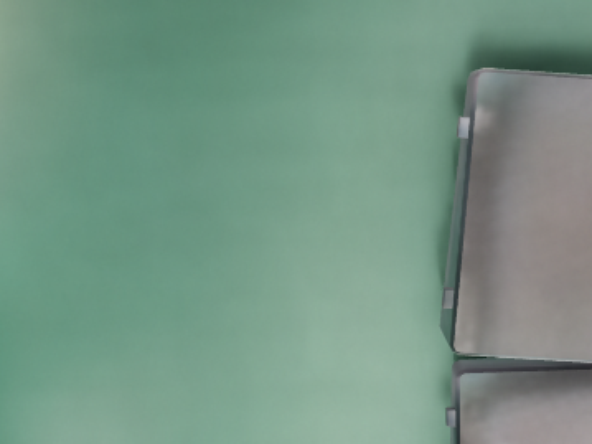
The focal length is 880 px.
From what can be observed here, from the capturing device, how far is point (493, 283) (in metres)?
0.170

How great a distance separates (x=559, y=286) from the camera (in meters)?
0.170

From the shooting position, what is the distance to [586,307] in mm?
170

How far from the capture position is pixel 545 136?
166 mm

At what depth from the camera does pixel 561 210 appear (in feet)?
0.551

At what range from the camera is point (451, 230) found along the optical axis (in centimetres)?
18.1

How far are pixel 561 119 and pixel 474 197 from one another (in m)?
0.022

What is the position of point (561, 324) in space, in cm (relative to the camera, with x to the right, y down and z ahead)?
(5.3, 2.0, 17.1)

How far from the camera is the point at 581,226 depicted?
168 mm

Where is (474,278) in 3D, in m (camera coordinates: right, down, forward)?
(0.035, 0.011, 0.170)

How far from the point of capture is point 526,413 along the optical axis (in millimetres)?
184

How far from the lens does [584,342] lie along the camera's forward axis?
0.171 meters

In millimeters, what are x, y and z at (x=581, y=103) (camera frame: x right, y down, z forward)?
(54, -22, 165)
